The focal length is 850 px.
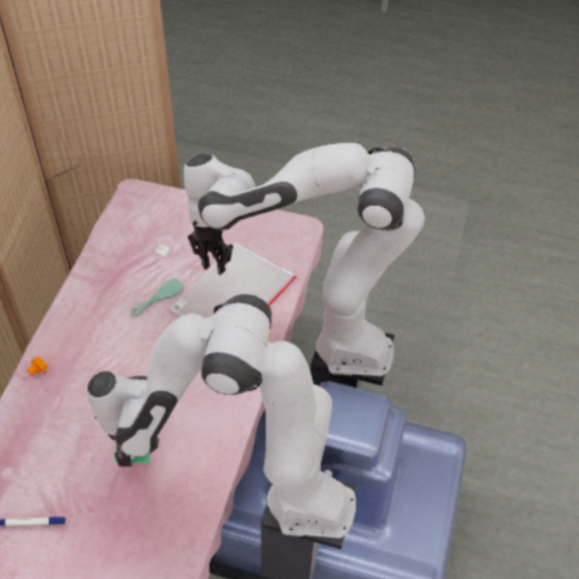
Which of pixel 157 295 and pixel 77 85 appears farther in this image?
pixel 77 85

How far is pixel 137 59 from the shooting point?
2.83m

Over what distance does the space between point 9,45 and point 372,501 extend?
1.80 meters

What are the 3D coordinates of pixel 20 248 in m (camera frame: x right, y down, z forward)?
(-0.953, -0.144, 2.975)

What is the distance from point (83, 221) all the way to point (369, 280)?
161.4 centimetres

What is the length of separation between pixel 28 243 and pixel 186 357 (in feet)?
5.16

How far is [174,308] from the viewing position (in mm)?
2547

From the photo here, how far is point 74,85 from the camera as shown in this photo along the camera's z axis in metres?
2.85

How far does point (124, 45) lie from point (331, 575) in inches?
70.59

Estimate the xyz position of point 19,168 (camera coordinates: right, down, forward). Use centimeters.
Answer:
(-92.8, -41.5, 288.7)

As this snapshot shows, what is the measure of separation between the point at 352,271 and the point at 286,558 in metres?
0.81

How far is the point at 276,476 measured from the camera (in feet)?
5.93

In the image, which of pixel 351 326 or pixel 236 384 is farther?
pixel 351 326

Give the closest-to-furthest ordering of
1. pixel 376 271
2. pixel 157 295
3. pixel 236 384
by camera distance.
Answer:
1. pixel 236 384
2. pixel 376 271
3. pixel 157 295

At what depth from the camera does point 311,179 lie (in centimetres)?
192.9

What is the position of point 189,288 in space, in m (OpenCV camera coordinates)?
(-0.307, -0.002, 2.603)

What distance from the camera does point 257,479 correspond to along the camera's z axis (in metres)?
2.59

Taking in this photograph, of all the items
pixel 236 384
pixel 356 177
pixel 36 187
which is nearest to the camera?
pixel 236 384

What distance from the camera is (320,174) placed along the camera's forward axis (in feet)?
6.28

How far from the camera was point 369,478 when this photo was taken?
7.479 feet

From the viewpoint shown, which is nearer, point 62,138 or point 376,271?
point 376,271

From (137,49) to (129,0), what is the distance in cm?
18.1

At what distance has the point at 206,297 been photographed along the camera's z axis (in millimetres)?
2581
